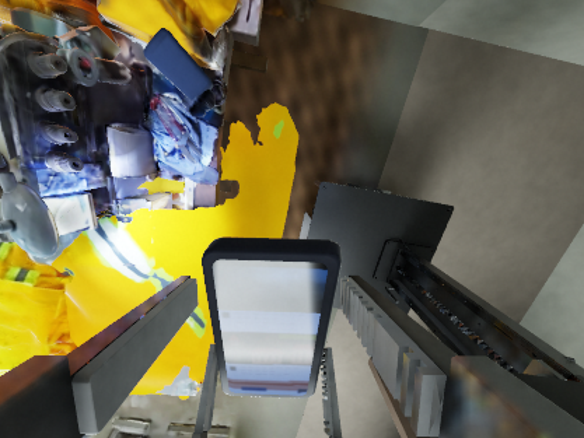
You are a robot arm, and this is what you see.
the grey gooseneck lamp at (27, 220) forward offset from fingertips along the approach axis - 13.3 cm
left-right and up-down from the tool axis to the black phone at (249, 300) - 1.4 cm left; 2.6 cm down
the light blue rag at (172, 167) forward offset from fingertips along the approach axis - 37.5 cm
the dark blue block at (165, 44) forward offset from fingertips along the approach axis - 25.9 cm
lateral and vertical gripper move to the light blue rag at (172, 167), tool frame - 19.4 cm left; 10.1 cm up
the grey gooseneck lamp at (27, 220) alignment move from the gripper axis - 23.3 cm left; 1.8 cm up
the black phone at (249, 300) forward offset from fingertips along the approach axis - 5.2 cm
